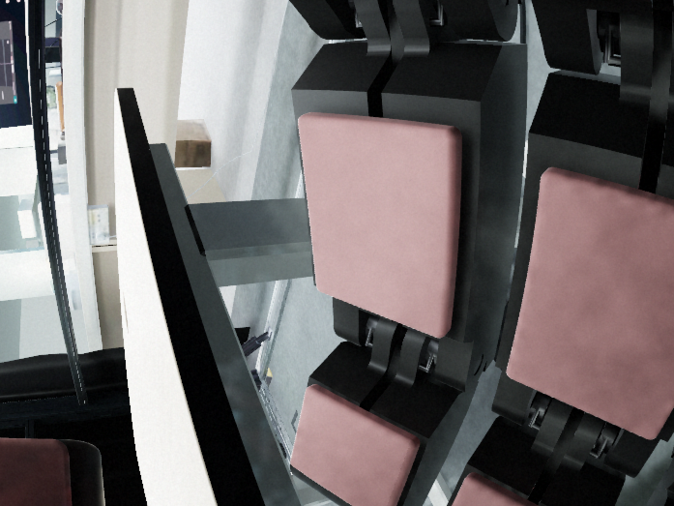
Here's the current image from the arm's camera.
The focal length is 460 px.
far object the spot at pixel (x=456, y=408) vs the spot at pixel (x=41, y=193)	the spot at pixel (x=41, y=193)
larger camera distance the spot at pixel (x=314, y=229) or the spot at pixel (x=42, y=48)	the spot at pixel (x=42, y=48)
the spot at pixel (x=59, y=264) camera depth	45.3 inches
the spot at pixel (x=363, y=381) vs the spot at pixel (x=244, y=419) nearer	the spot at pixel (x=363, y=381)
